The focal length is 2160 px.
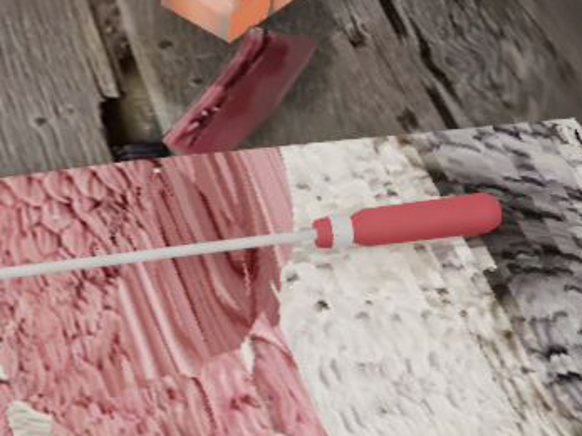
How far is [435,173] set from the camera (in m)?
0.795

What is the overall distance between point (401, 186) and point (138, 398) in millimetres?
143

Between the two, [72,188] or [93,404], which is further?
[72,188]

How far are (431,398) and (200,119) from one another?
0.170m

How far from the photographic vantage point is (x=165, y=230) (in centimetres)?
76.2

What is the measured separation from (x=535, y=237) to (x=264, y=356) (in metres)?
0.117

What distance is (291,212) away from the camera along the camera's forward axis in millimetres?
774

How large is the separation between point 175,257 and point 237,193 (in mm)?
41

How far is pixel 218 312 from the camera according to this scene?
0.733 m

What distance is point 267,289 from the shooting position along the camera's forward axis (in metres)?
0.743

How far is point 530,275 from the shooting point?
75.6 centimetres

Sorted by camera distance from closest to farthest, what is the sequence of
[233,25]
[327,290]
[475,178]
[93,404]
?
1. [93,404]
2. [327,290]
3. [475,178]
4. [233,25]

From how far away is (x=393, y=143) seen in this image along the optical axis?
2.645 ft

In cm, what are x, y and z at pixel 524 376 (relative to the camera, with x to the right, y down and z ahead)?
(7.8, 5.3, 71.8)

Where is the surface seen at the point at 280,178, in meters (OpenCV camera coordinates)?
(-0.004, -0.014, 0.787)

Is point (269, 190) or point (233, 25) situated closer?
point (269, 190)

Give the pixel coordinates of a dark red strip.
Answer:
[225,108]

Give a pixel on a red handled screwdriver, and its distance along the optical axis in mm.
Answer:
(465, 222), 761 mm

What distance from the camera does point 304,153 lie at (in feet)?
2.620
